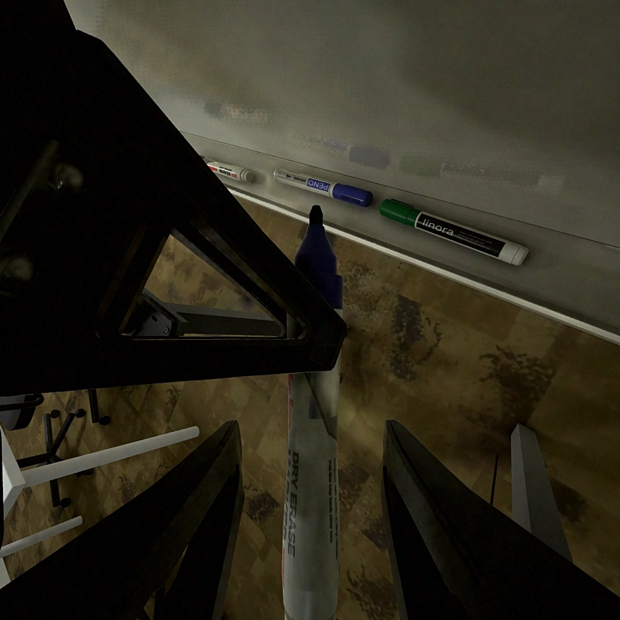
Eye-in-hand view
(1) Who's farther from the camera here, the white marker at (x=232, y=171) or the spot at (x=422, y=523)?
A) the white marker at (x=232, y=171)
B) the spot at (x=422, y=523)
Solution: A)
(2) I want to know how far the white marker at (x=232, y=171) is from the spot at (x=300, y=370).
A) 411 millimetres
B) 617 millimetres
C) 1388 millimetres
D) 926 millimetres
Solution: A)
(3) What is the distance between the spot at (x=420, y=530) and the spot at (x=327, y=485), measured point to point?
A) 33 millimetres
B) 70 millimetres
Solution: A)
